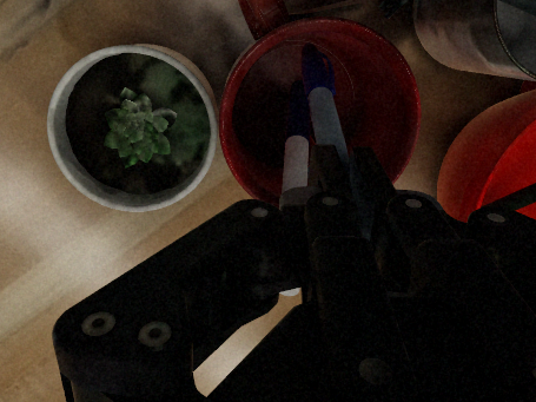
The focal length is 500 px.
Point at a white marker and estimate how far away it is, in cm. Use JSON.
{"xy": [293, 155], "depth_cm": 23.4}
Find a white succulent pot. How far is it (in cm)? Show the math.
Position in the image: (132, 140)
Edges: (132, 45), (132, 212)
Span in pixels = 212 − 45 = 167 px
Real span ≈ 8.0 cm
Depth = focal length × real span ÷ span in pixels = 500 × 8.0 ÷ 167 = 24.0 cm
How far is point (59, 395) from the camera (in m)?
0.34
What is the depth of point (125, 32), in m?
0.28
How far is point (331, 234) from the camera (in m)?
0.11
